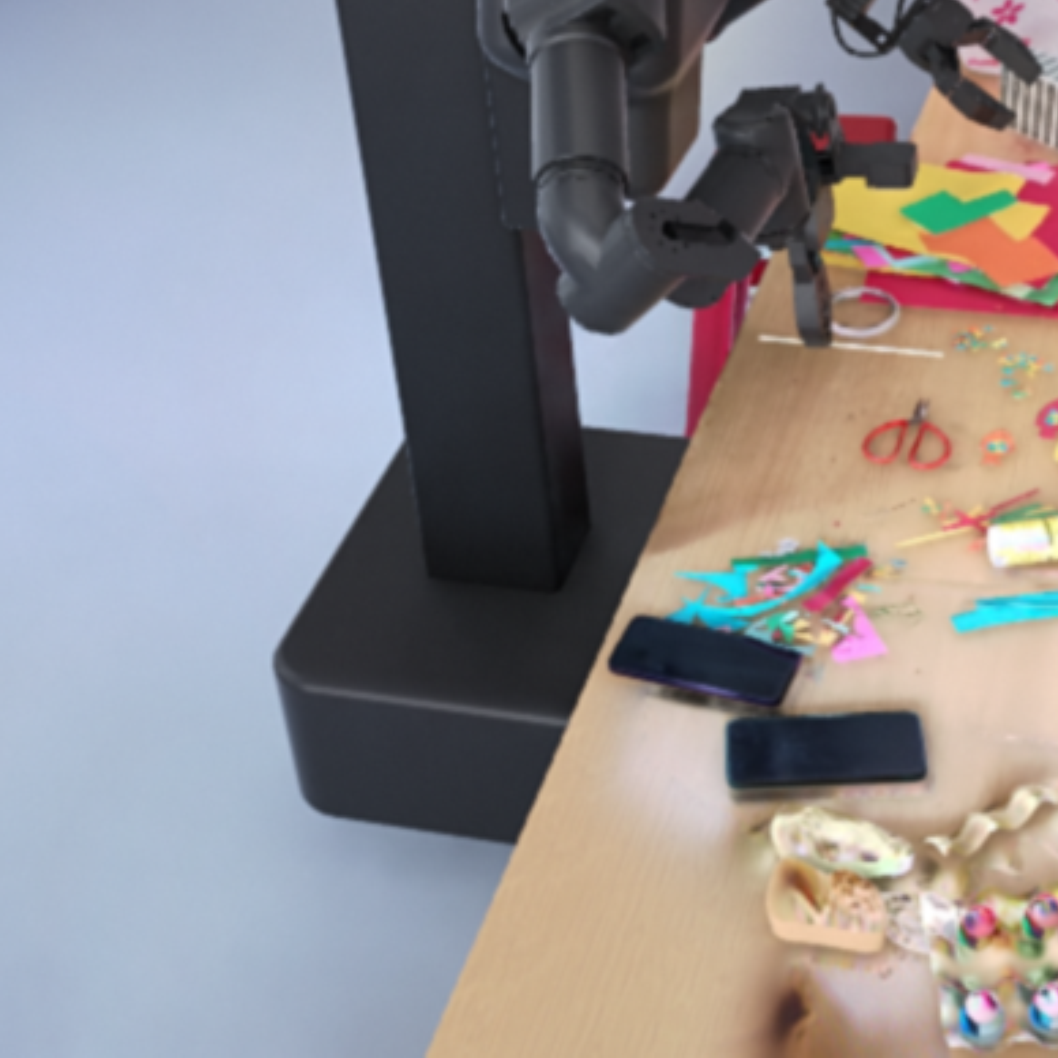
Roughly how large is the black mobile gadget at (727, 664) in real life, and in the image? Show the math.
True size: about 16.6 cm
Endpoints: (616, 642), (793, 678)
Apparent size = sqrt((793 - 616)^2 + (678 - 642)^2) = 181 px
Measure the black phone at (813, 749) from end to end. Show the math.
True size: about 16.6 cm
Endpoints: (725, 754), (923, 745)
Apparent size = sqrt((923 - 725)^2 + (754 - 745)^2) = 198 px
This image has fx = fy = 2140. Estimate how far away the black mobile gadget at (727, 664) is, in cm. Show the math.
Distance from the camera = focal length * true size / apparent size = 2140 * 16.6 / 181 = 196.3 cm
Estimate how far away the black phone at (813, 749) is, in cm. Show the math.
Distance from the camera = focal length * true size / apparent size = 2140 * 16.6 / 198 = 179.4 cm
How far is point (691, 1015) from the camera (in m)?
1.583
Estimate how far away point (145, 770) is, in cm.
288.0
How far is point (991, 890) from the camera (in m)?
1.637
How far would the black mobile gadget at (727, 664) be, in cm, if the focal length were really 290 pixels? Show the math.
Distance from the camera = focal length * true size / apparent size = 290 * 16.6 / 181 = 26.6 cm
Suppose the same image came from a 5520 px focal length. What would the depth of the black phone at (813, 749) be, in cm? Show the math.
Distance from the camera = focal length * true size / apparent size = 5520 * 16.6 / 198 = 462.8 cm
